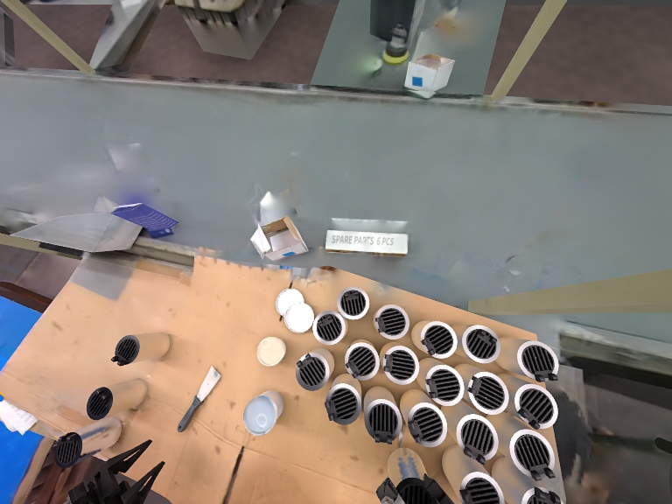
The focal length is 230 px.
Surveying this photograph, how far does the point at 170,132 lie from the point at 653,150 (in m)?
1.91

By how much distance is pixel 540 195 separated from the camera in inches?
31.48

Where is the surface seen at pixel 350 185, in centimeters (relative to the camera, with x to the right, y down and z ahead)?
(5.6, -25.6, 89.2)

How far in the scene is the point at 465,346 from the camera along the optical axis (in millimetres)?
538

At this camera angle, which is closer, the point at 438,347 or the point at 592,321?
the point at 438,347

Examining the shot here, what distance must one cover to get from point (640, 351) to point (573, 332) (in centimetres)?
16.7

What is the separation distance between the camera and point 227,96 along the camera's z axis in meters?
1.10

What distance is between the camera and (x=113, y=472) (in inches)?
20.75

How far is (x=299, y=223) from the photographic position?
87.1 cm

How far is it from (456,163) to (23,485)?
246.3 centimetres

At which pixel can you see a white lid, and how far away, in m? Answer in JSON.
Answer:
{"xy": [301, 312], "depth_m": 0.692}

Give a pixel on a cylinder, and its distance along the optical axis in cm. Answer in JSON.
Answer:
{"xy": [395, 318], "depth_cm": 57.1}

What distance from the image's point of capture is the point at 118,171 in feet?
3.42

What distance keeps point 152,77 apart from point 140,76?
7.6 centimetres

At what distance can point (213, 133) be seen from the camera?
104.3 centimetres

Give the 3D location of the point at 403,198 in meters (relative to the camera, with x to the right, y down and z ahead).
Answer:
(0.252, -0.200, 0.853)

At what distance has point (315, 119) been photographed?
1000mm

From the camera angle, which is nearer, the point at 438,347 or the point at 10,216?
the point at 438,347

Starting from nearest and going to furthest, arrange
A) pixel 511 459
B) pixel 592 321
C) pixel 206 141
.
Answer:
pixel 511 459 → pixel 592 321 → pixel 206 141
